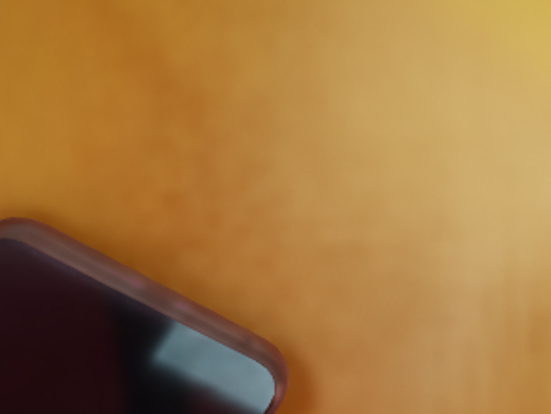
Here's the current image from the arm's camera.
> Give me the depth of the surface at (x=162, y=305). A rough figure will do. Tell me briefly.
About 6 inches from the camera.
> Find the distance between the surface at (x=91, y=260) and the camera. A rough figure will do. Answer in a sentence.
I'd say 6 inches.
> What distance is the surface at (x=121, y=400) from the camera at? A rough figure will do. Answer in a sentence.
It's about 6 inches away.
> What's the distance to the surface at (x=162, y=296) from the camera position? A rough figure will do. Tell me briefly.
Estimated at 6 inches.
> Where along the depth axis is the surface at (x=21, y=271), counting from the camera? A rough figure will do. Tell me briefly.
6 inches or so.
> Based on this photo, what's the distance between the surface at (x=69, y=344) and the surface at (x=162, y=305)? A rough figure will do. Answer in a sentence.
I get 1 inch.
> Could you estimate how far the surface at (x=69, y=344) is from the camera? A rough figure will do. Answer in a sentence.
I'd estimate 6 inches.
